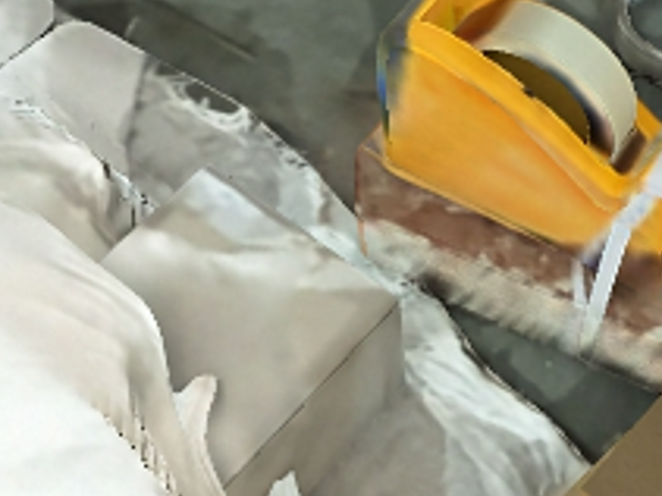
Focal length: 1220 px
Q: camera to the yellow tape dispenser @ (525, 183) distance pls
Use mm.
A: 647 mm
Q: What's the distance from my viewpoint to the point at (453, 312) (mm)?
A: 734 mm
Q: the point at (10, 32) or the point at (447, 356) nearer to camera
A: The point at (447, 356)
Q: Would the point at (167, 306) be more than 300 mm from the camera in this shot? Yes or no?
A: Yes
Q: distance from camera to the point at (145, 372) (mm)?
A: 578 mm
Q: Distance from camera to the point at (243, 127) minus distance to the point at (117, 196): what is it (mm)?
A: 116 mm
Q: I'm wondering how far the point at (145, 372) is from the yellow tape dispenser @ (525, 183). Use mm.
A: 219 mm
